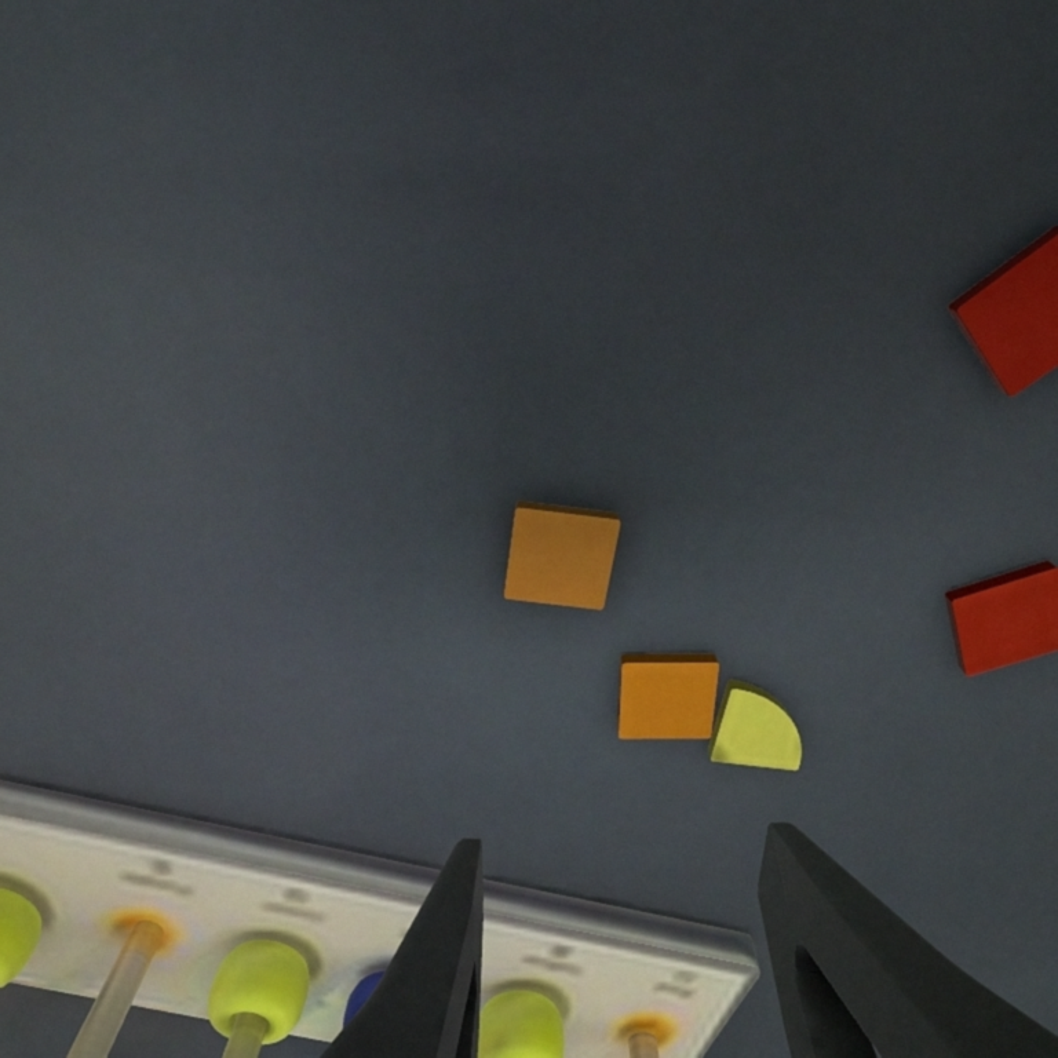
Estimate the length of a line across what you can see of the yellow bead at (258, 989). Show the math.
Physical span ≈ 2.7 cm
Edge pixels: (213, 981), (305, 999)
Span in pixels = √((305 - 213)² + (999 - 981)²) = 94 px
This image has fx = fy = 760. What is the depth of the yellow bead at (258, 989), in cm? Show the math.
Distance from the camera = focal length × physical span / span in pixels = 760 × 2.7 / 94 = 21.8 cm
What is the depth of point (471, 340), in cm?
16.4
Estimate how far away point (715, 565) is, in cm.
18.7
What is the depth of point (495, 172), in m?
0.150
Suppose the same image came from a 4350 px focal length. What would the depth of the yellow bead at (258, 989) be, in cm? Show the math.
Distance from the camera = focal length × physical span / span in pixels = 4350 × 2.7 / 94 = 124.9 cm
